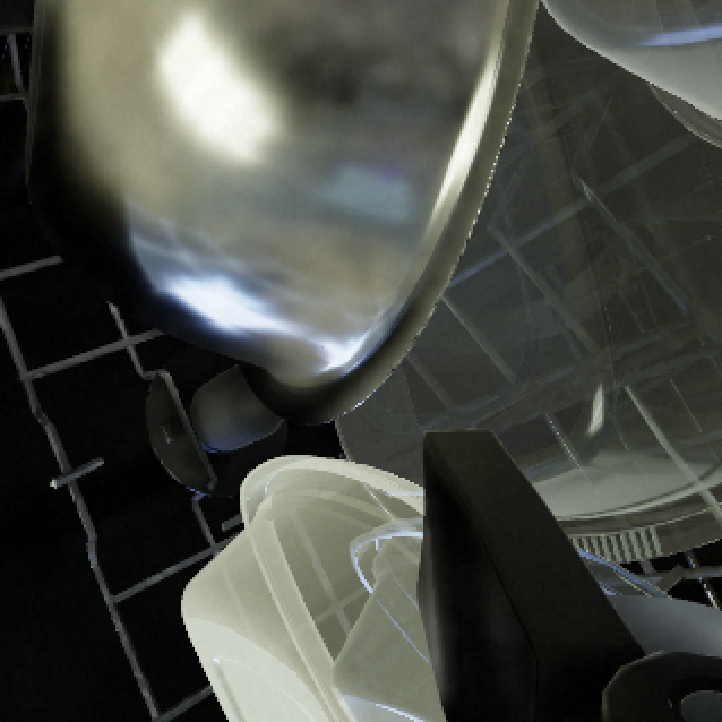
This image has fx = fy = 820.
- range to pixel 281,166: 7.4 inches
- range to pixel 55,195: 8.6 inches
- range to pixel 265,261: 8.2 inches
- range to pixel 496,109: 7.2 inches
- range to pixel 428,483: 3.5 inches
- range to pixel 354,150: 7.4 inches
